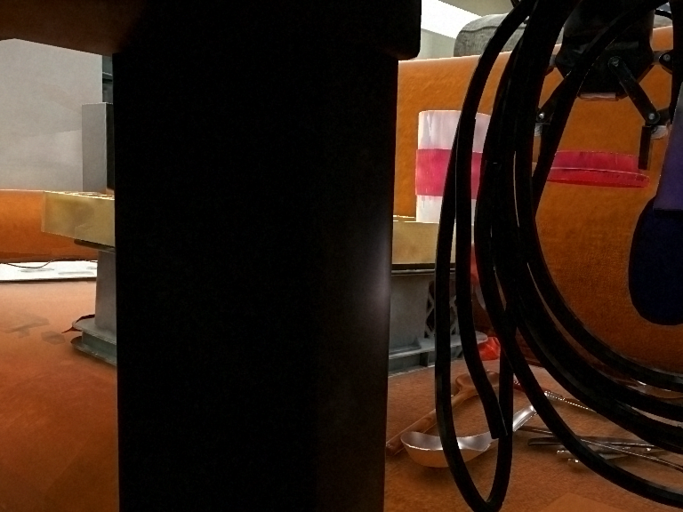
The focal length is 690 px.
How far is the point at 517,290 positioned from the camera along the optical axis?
0.797 feet

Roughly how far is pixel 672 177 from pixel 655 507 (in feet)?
0.889

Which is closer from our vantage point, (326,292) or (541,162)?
(326,292)

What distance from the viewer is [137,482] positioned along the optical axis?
22.9cm

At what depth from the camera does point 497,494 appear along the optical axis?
10.02 inches

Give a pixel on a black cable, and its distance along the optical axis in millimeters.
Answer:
[525,156], 236 millimeters

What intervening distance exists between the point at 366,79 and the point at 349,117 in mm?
15

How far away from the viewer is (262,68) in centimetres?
18.6

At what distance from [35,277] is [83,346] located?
1.741 feet

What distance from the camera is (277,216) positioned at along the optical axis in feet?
0.616

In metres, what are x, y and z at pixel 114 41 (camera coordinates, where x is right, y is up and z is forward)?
(-0.065, 0.062, 0.197)

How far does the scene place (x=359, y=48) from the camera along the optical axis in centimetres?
19.5

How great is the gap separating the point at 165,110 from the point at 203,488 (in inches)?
4.59

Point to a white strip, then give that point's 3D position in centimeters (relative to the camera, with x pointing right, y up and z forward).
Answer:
(68, 273), at (-48.5, -3.1, 122.0)

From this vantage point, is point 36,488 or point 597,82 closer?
point 36,488

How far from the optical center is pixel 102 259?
70.0 cm

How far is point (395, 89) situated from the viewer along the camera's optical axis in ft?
0.705

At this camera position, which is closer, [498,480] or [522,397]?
[498,480]

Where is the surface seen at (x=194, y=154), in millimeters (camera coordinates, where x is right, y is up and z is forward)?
(-43, 30, 202)
